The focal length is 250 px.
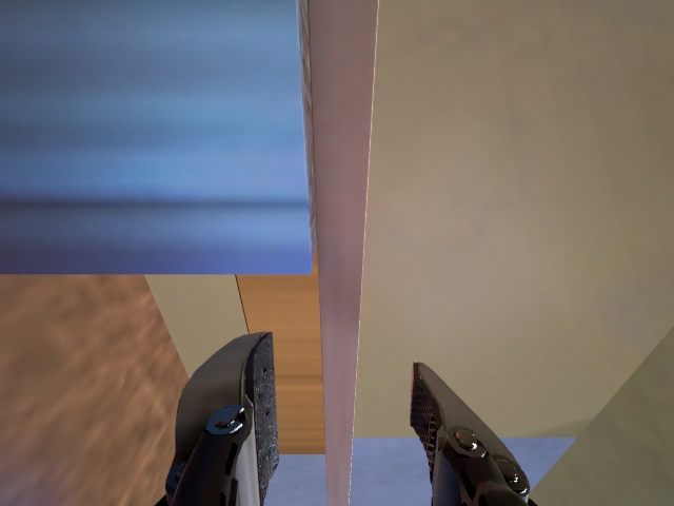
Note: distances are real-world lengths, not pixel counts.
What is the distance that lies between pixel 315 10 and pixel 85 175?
0.087m

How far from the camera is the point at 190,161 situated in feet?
0.257

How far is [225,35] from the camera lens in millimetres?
64

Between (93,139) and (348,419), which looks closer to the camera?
(93,139)

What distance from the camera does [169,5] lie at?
0.061m

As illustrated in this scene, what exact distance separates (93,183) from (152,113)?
33 millimetres

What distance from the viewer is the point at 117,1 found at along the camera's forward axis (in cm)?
6.1

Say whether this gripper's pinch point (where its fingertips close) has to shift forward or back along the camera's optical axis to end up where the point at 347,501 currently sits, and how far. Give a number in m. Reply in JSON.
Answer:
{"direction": "forward", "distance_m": 0.097}

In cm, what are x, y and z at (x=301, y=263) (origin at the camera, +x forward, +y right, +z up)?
(9.6, -1.4, -0.4)

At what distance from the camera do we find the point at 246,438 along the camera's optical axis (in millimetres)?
61

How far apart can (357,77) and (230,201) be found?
5.6 centimetres

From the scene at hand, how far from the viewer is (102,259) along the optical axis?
0.095m

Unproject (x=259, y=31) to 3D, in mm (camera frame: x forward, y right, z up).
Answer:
(63, -20, 57)

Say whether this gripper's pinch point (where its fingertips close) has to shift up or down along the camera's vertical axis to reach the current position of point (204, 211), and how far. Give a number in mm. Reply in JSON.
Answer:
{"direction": "up", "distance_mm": 70}

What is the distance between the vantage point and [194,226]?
0.089 m

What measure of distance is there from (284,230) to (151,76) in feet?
0.184

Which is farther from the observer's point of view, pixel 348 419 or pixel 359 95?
pixel 348 419

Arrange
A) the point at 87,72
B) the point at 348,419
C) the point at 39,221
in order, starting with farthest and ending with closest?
the point at 348,419 → the point at 39,221 → the point at 87,72

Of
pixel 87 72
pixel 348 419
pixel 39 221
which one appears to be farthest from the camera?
pixel 348 419

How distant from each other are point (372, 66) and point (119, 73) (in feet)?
0.230

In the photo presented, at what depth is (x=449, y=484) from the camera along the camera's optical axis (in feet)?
0.207

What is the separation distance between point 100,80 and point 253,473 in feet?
0.375

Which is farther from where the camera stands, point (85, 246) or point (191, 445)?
point (85, 246)

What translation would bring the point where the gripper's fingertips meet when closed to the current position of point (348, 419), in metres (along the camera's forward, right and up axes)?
(0.038, 0.004, -0.049)

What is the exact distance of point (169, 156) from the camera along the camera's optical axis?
78 millimetres

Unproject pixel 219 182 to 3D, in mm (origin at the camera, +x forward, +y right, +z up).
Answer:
(81, -39, 23)

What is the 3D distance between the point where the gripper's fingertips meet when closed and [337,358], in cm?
1.2
